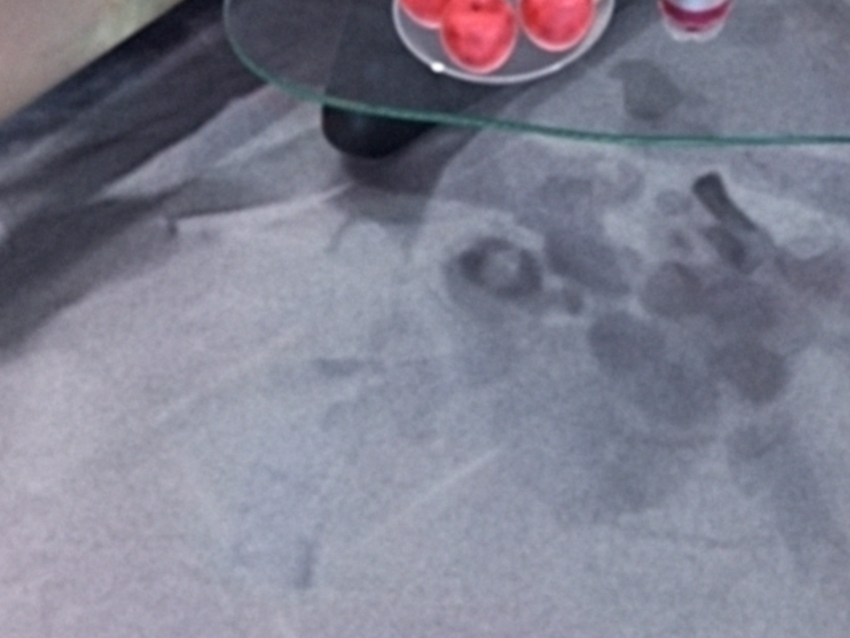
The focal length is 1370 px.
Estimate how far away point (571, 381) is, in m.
1.547
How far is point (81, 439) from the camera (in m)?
1.568
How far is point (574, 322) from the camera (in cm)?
158.6
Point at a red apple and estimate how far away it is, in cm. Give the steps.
Location: (465, 28)
Edge pixels: (443, 12), (512, 46)
Apparent size = √((512 − 443)² + (46 − 12)²) = 77 px
Actual size ≈ 6.9 cm
Depth = focal length × actual size / apparent size = 1370 × 6.9 / 77 = 122.8 cm
